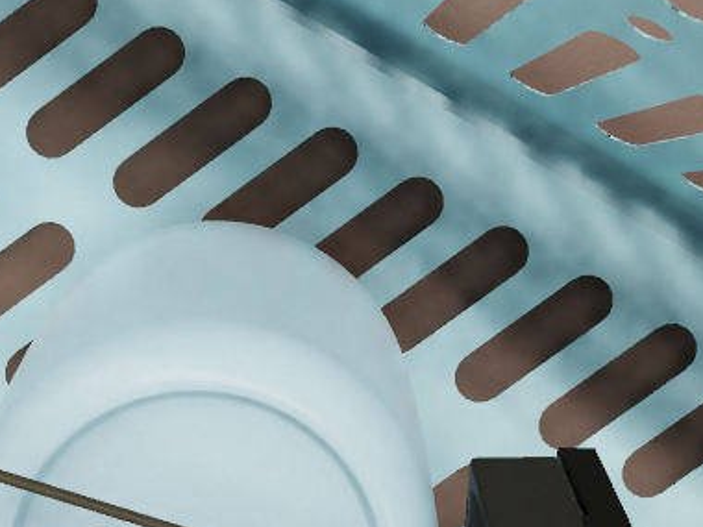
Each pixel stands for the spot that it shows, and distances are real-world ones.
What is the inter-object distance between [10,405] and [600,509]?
0.068 m

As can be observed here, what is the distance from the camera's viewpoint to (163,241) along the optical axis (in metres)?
0.186

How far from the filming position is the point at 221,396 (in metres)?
0.126

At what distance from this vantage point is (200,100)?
206 mm

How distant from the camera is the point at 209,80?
0.675 feet

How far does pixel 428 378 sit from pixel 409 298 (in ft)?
0.049

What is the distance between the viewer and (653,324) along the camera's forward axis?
217 mm

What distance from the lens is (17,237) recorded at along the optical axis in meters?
0.205

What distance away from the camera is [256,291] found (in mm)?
148

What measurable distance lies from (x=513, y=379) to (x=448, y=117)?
5.0 cm

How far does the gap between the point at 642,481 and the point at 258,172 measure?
92mm

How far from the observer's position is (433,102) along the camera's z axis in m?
0.209

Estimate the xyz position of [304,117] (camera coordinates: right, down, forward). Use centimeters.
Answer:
(-0.9, -2.6, 20.8)

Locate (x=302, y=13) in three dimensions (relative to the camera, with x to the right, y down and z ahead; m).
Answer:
(-0.009, -0.045, 0.206)

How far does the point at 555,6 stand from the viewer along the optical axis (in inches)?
5.86

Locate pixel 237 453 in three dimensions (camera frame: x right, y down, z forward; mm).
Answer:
(-13, 21, 127)

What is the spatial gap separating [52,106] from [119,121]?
0.013 m

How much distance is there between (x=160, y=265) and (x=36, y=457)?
0.150 ft
